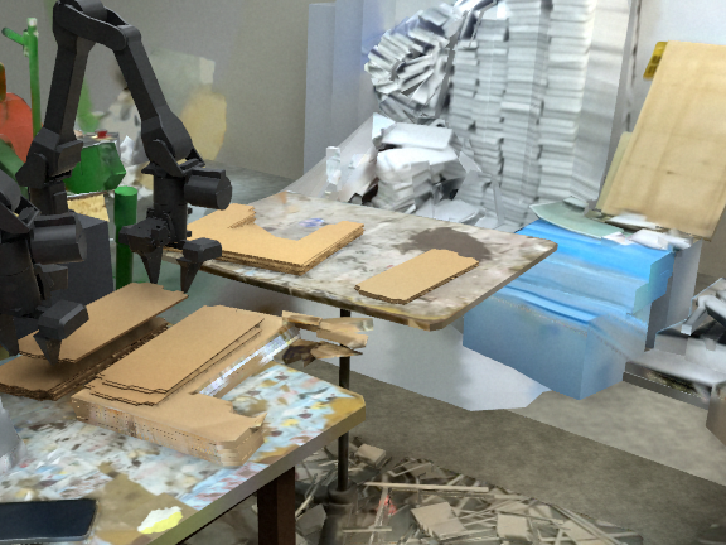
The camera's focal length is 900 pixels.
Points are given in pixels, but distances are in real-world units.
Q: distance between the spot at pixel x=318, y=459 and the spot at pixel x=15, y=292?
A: About 4.5 ft.
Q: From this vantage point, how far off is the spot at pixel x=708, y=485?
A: About 7.8 ft.
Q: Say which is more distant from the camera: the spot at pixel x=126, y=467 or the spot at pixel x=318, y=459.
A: The spot at pixel x=318, y=459.
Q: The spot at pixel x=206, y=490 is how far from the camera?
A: About 3.8 ft.
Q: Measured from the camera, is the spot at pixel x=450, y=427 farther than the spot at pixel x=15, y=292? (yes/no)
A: Yes.
